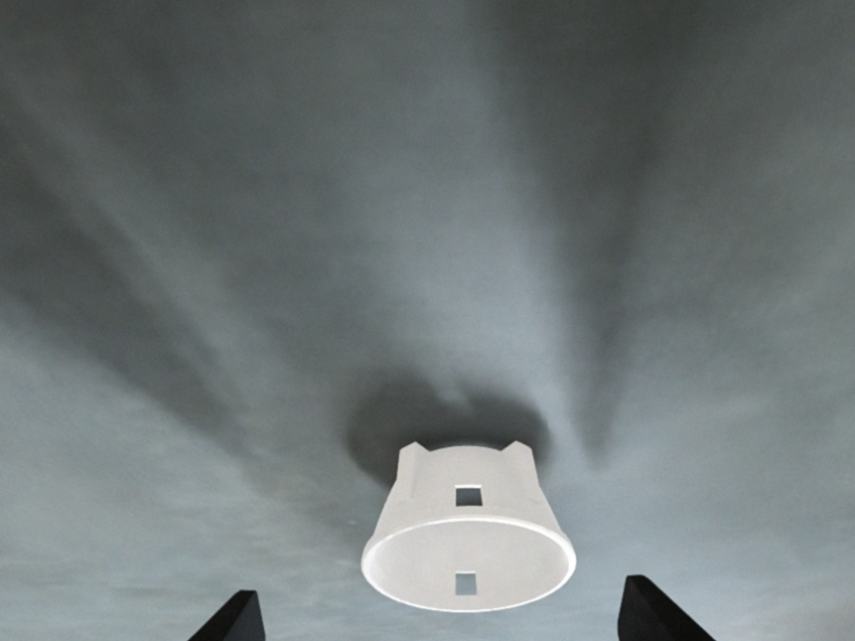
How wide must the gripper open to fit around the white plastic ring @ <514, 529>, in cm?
Close to 3 centimetres.
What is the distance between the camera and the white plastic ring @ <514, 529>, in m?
Estimated at 0.11 metres.
